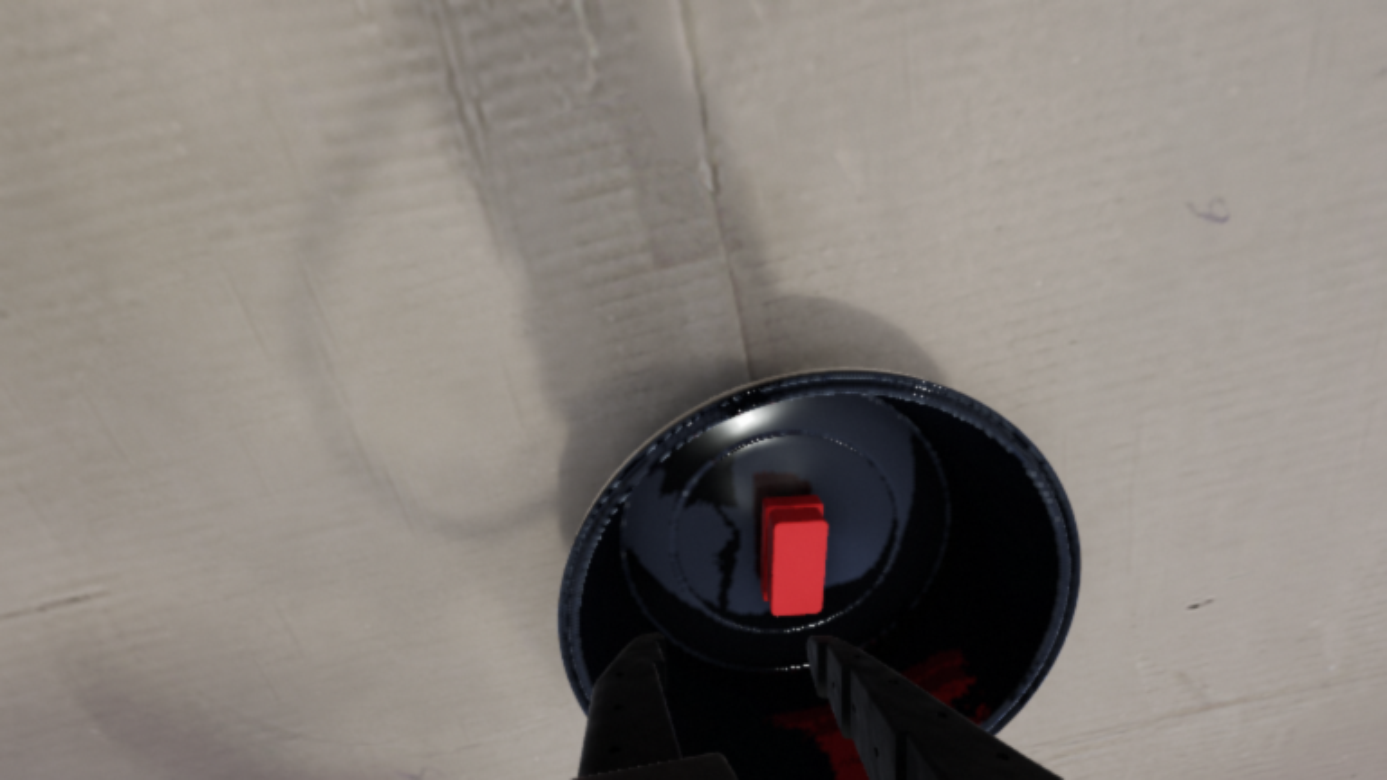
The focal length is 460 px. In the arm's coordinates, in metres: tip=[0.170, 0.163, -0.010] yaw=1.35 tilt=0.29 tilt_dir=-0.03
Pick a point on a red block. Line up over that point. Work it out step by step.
Red block: pixel (793, 594)
Where the gripper would land: (714, 518)
Gap right in the image ≈ 0.025 m
Gap up in the image ≈ -0.020 m
Image right, in the arm's axes = (cos(yaw), sin(yaw)) = (cos(1.35), sin(1.35)) = (0.219, 0.976)
Image up, in the arm's axes = (-sin(yaw), cos(yaw)) = (-0.976, 0.219)
Move = gap right × image right + gap up × image up = 0.025 × (0.219, 0.976) + (-0.020) × (-0.976, 0.219) = (0.025, 0.020) m
Target = tip + move = (0.170, 0.163) + (0.025, 0.020) = (0.195, 0.183) m
Length of the move = √(0.025² + 0.020²) = 0.032 m
Lined up before the move (within 0.02 m)? 0.032 ≥ 0.02, so no
